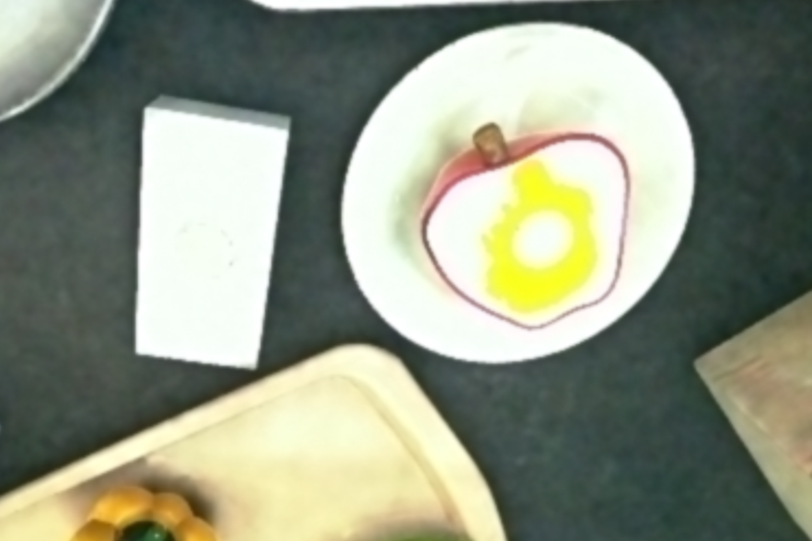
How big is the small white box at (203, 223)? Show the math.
Physical span ≈ 7.3 cm
Edge pixels: (185, 358), (219, 105)
Span in pixels = √((219 - 185)² + (358 - 105)²) = 255 px
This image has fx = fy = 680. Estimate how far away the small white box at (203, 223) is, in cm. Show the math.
Distance = focal length × physical span / span in pixels = 680 × 7.3 / 255 = 19.5 cm
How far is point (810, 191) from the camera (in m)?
0.203
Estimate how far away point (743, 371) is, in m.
0.208
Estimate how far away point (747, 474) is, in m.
0.255
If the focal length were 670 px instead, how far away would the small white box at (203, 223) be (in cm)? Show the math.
Distance = focal length × physical span / span in pixels = 670 × 7.3 / 255 = 19.2 cm
